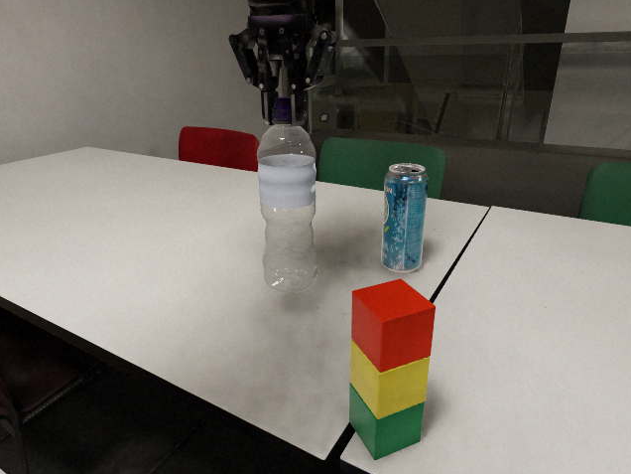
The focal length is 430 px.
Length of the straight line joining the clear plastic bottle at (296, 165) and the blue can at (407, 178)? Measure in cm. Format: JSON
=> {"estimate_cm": 20.1}
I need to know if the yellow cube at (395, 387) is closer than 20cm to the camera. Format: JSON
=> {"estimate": false}
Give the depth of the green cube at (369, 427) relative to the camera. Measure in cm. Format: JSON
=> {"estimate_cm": 37.7}
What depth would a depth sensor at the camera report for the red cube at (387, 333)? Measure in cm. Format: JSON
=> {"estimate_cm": 32.7}
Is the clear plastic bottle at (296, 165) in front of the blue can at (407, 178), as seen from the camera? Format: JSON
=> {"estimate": true}
